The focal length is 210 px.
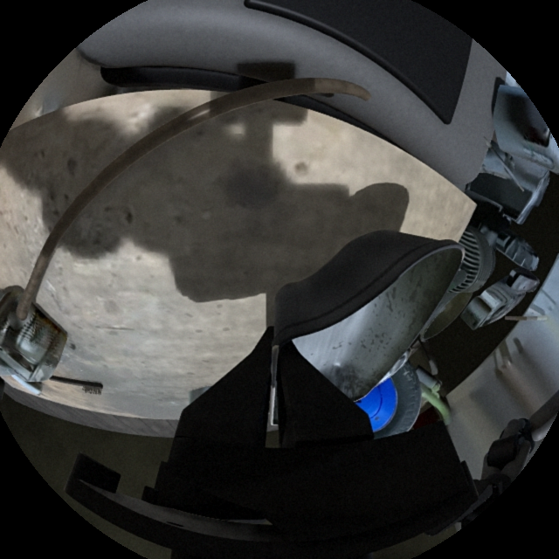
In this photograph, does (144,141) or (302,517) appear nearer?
(302,517)

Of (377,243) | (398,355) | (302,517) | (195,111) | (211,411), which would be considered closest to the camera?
(302,517)

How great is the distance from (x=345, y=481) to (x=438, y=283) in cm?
11.3

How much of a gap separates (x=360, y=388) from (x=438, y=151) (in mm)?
265

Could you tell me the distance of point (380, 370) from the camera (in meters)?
0.161

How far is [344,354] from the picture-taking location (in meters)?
0.198

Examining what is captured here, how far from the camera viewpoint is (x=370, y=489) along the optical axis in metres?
0.026

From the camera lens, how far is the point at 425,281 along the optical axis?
0.107 m

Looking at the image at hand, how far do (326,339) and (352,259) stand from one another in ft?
0.322

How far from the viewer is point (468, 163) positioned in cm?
15.5

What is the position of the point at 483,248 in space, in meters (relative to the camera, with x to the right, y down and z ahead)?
(0.387, -0.059, 0.269)

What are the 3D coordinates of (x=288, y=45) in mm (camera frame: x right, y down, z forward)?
(6, -150, 77)

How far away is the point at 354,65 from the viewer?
0.289 feet

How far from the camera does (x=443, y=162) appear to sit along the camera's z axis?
0.165m

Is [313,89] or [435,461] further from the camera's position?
[313,89]

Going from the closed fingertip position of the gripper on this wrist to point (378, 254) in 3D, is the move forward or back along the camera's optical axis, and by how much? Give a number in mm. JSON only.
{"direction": "back", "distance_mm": 28}

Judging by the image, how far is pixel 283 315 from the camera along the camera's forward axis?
0.306 ft

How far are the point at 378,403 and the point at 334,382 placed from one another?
18.21 inches

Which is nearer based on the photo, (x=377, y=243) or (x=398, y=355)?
(x=377, y=243)

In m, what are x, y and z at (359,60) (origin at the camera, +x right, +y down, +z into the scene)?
(0.056, -0.154, 0.085)

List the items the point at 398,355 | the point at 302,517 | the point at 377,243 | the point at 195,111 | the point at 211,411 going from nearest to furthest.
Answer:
1. the point at 302,517
2. the point at 211,411
3. the point at 195,111
4. the point at 377,243
5. the point at 398,355

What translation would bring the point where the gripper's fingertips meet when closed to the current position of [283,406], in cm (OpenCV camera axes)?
(0.4, 2.8, -2.9)

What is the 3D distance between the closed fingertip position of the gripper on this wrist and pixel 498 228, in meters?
0.581

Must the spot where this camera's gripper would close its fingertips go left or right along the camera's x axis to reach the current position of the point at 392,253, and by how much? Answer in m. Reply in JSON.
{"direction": "right", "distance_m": 0.051}

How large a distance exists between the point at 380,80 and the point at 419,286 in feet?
0.506

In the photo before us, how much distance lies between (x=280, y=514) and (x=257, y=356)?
0.055 metres

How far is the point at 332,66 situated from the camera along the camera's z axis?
0.091 meters
